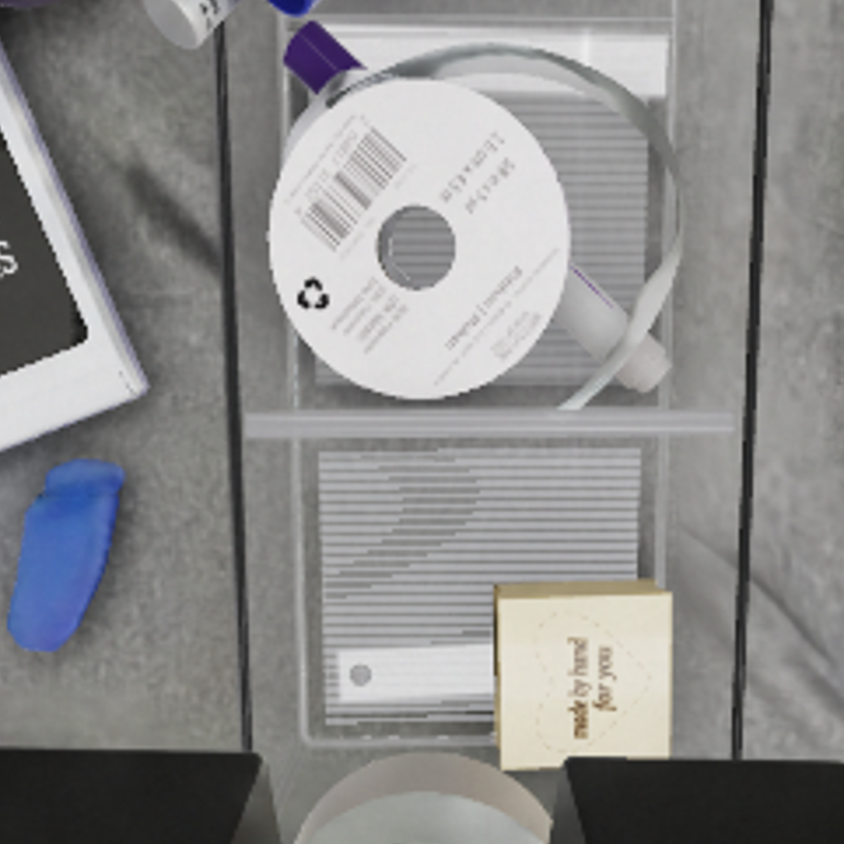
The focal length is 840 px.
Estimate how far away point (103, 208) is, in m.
0.245
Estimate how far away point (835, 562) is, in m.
0.267
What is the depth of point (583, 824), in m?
0.045
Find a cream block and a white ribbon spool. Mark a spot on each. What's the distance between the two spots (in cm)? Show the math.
Cream block: pixel (565, 677), depth ≈ 24.0 cm
White ribbon spool: pixel (337, 309), depth ≈ 22.9 cm
Offset across the image ≈ 12.1 cm
Depth offset = 24.0 - 22.9 = 1.1 cm
Total distance = √(offset across the image² + depth offset²) = √(12.1² + 1.1²) = 12.1 cm
